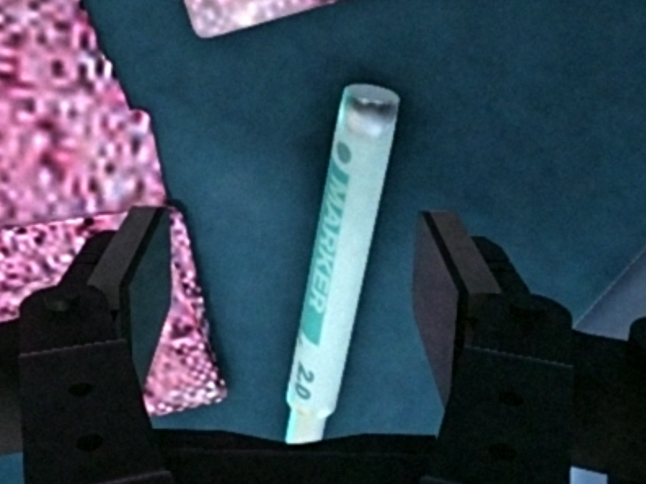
Find the left/right offset of the pink strip relative to the tips of the gripper.
[A] left 0.078 meters [B] right 0.078 meters
[A]
Which way is the white marker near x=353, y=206 from the gripper, left or right?
[A] right [B] left
[A]
Relative move from jaws to point x=526, y=41?
[A] right 0.061 meters; down 0.032 meters; forward 0.071 meters [B] left 0.061 meters; down 0.032 meters; forward 0.071 meters [C] right 0.061 meters; up 0.032 meters; forward 0.071 meters [D] left 0.061 meters; up 0.032 meters; forward 0.071 meters
[C]
Distance the end effector must still advance to draw level with the white marker?
[A] 0.097 meters [B] 0.156 meters [C] 0.061 meters [D] 0.038 meters
[C]
By how much should the gripper move forward to bring its tips level with the pink strip?
[A] 0.016 meters [B] 0.074 meters [C] 0.035 meters
[B]
